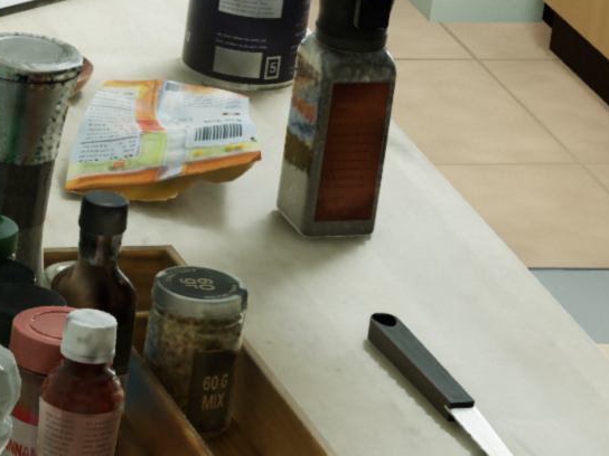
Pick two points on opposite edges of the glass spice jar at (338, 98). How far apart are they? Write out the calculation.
Actual size ≈ 6.8 cm
Opposite edges: (292, 92), (391, 106)
Size in pixels = √((391 − 292)² + (106 − 92)²) = 100 px
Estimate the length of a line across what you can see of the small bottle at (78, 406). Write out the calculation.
Actual size ≈ 4.4 cm
Opposite edges: (39, 405), (123, 409)
Size in pixels = √((123 − 39)² + (409 − 405)²) = 84 px
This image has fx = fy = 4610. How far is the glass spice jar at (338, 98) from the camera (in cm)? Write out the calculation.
Depth = focal length × actual size / size in pixels = 4610 × 6.8 / 100 = 313.5 cm
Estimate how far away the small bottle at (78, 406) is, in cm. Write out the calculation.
Depth = focal length × actual size / size in pixels = 4610 × 4.4 / 84 = 241.5 cm
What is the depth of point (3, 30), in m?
3.25
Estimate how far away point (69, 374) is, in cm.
239.3
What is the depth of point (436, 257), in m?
2.96
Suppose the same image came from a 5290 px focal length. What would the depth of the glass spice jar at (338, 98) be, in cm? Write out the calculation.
Depth = focal length × actual size / size in pixels = 5290 × 6.8 / 100 = 359.7 cm
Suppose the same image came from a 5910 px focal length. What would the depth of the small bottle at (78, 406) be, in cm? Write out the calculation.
Depth = focal length × actual size / size in pixels = 5910 × 4.4 / 84 = 309.6 cm
